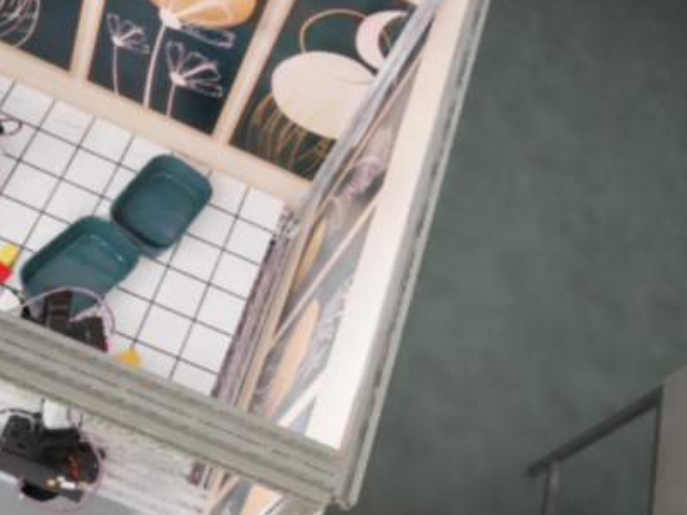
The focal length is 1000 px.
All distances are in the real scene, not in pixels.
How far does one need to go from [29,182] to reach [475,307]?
1.747 meters

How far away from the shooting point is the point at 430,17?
5.994 ft

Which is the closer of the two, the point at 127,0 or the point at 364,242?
the point at 364,242

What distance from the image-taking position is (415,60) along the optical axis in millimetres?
1854

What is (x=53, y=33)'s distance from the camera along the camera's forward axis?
2170 millimetres

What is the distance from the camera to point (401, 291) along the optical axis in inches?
50.62

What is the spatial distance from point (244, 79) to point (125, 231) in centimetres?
41.8

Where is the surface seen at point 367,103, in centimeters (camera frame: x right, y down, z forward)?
(5.0, -31.9, 205.9)

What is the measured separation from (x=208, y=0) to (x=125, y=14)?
20.4cm

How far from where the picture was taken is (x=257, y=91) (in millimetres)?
2153

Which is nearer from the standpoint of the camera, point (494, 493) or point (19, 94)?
point (19, 94)

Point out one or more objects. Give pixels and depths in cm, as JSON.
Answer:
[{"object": "teal container", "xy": [182, 194], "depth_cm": 233.5}]

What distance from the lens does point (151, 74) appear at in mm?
2196

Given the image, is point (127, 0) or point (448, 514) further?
point (448, 514)

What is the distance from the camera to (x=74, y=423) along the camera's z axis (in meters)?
1.808

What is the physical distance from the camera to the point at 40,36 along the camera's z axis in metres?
2.190

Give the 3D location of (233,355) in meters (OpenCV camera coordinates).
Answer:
(-0.247, 0.220, 2.245)

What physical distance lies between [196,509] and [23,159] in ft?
2.867
